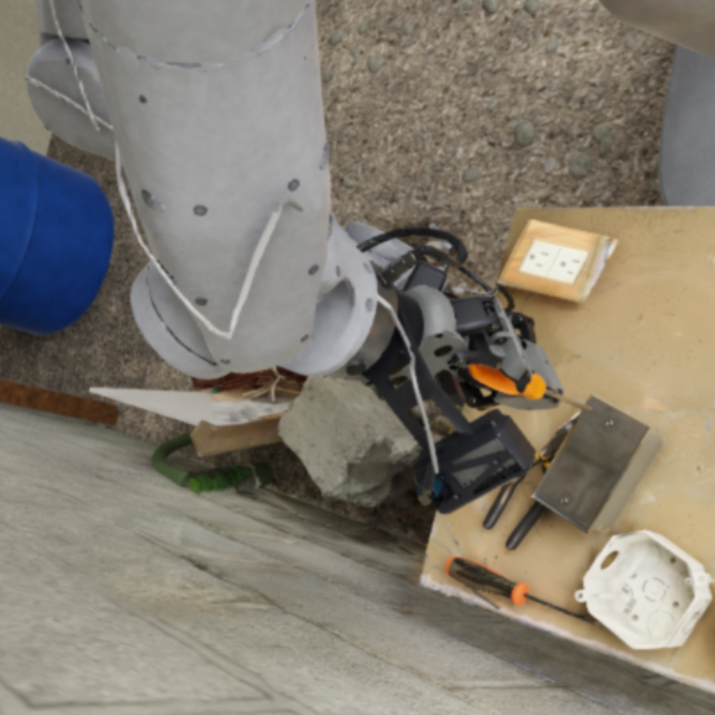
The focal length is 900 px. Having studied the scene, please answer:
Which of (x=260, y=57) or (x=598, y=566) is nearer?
(x=260, y=57)

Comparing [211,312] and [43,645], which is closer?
[211,312]

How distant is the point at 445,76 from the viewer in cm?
210.8

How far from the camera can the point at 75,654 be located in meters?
0.59

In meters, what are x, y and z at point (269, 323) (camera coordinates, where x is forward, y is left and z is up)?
(0.435, 0.043, 0.016)

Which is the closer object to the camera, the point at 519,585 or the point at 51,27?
the point at 51,27

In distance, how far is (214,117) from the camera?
31.8 centimetres

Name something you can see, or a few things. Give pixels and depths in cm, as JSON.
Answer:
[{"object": "metal box", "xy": [608, 515], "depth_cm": 82.2}, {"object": "white octagonal junction box", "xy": [652, 614], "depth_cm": 79.5}, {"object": "double outlet", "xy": [570, 258], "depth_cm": 90.7}]

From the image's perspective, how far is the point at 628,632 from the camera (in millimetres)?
791

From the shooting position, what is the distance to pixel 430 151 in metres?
2.08

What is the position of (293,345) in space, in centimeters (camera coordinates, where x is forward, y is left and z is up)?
(46.3, 3.3, 0.6)

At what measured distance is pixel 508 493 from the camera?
0.91 metres

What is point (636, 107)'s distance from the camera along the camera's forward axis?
176.6 cm

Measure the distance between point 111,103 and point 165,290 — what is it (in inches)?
5.84

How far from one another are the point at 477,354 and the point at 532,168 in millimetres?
1374

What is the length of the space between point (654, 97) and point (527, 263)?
3.194 ft

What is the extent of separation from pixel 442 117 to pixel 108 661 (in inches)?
67.11

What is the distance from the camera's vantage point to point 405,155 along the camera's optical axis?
2133 millimetres
